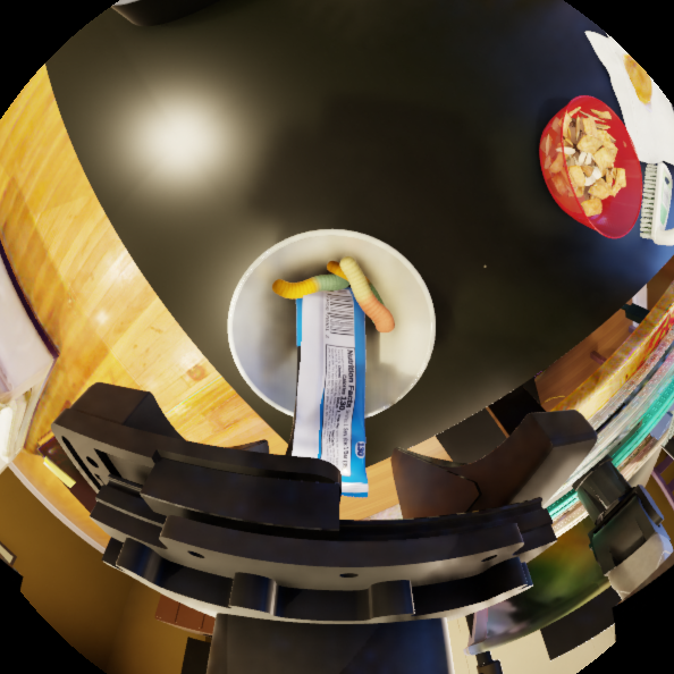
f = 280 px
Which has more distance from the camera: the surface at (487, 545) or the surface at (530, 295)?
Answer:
the surface at (530, 295)
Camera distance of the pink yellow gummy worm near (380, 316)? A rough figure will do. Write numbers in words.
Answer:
eighteen centimetres
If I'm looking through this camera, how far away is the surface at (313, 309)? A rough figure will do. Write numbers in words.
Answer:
seventeen centimetres
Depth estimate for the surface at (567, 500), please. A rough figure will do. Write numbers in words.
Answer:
twenty-two centimetres
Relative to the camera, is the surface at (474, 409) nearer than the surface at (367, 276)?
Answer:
no
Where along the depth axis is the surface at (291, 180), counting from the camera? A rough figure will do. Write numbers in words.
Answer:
seventeen centimetres
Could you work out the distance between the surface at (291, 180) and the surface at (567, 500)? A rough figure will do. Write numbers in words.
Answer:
forty-five centimetres
